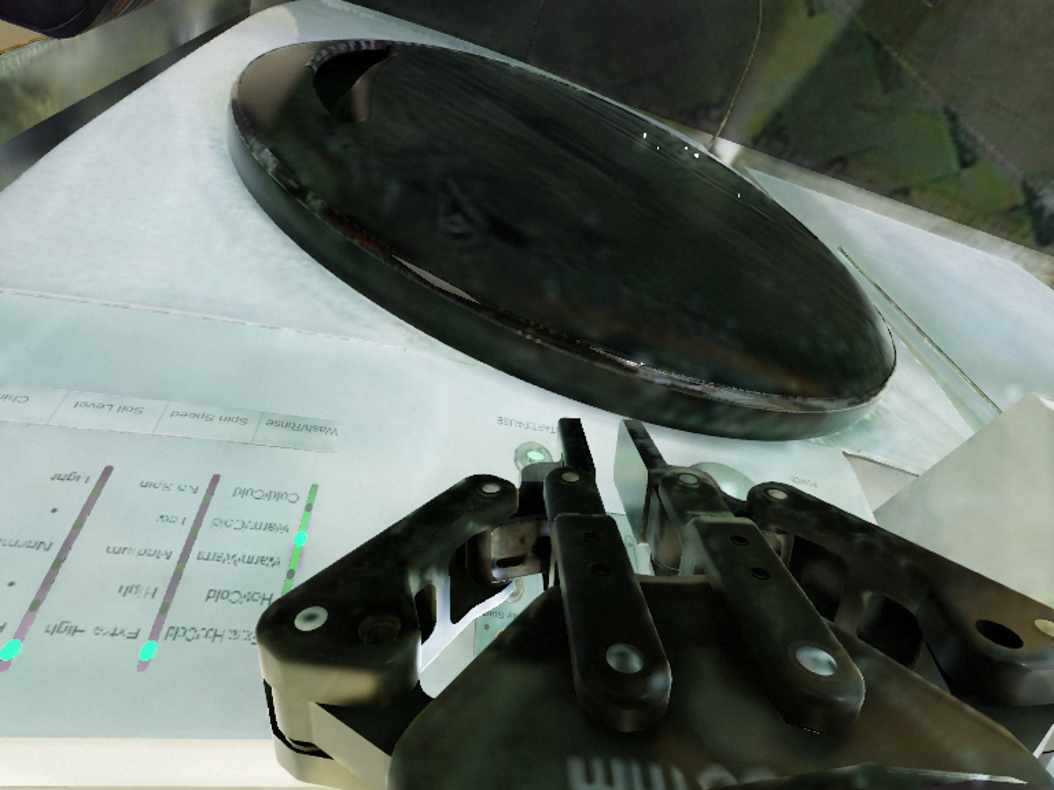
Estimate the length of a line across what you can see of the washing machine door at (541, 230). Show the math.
Actual size ≈ 45.2 cm
Opposite edges: (230, 87), (887, 390)
Size in the image = √((887 - 230)² + (390 - 87)²) = 724 px
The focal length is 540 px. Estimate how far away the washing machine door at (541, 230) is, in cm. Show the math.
Distance from the camera = focal length × actual size / size in the image = 540 × 45.2 / 724 = 33.7 cm
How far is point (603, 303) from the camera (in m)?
0.268
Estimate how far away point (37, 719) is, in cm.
14.0
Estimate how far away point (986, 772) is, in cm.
6.5
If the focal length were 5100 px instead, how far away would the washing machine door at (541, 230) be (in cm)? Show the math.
Distance from the camera = focal length × actual size / size in the image = 5100 × 45.2 / 724 = 318.4 cm
